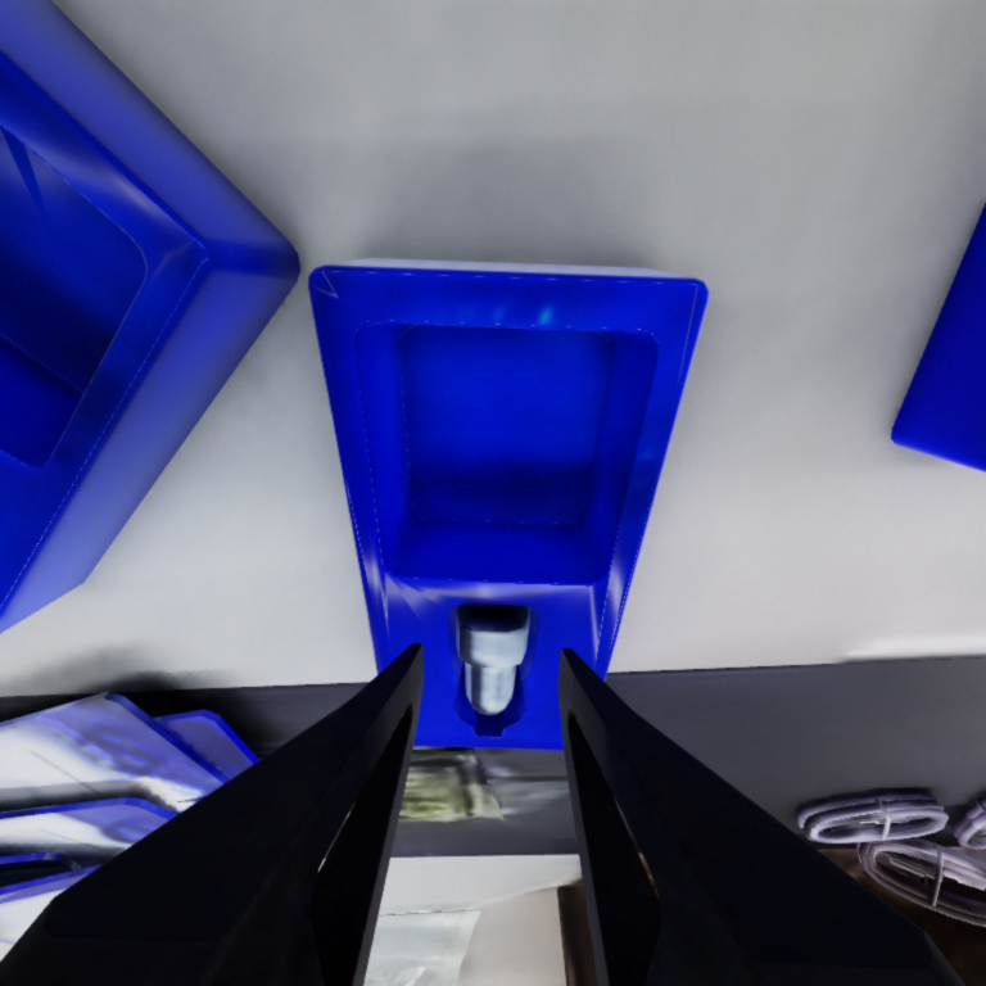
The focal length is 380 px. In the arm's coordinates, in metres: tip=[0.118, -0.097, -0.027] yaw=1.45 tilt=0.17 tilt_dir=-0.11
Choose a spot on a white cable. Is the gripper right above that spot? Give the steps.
White cable: at (865, 823)
Spot straight below the gripper: (491, 650)
Gap right in the picture ≈ 0.229 m
Gap up in the picture ≈ -0.182 m
Picture right, in the arm's axes = (cos(yaw), sin(yaw)) = (cos(1.45), sin(1.45)) = (0.121, 0.993)
Picture up, in the arm's axes = (-sin(yaw), cos(yaw)) = (-0.993, 0.121)
Move = gap right * picture right + gap up * picture up = 0.229 * (0.121, 0.993) + (-0.182) * (-0.993, 0.121) = (0.208, 0.205) m
New position = tip + move = (0.118, -0.097) + (0.208, 0.205) = (0.326, 0.108) m
Distance to move = sqrt(0.208^2 + 0.205^2) = 0.292 m
Lined up (within 0.02 m)? 0.292 >= 0.02, so no
